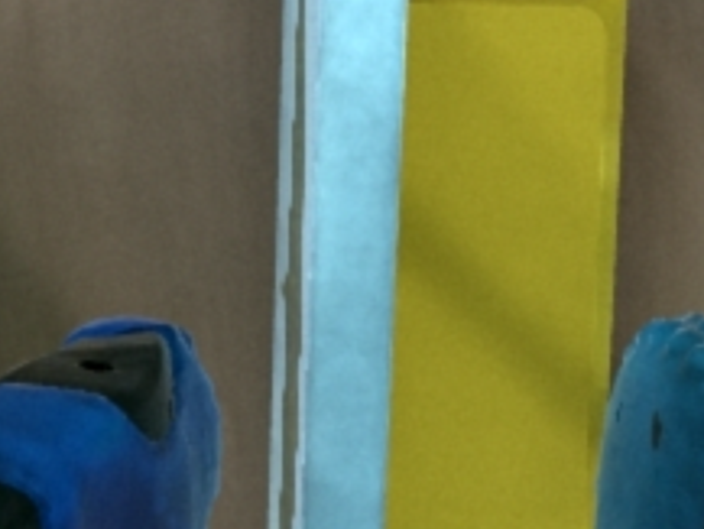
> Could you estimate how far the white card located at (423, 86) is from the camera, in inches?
8.0 inches
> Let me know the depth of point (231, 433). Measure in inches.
9.0 inches
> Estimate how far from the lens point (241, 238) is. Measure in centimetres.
22.8 centimetres
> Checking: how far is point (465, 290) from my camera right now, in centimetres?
20.5 centimetres
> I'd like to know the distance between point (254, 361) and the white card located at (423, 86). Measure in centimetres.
4.4 centimetres
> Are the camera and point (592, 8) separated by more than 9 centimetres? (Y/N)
Y
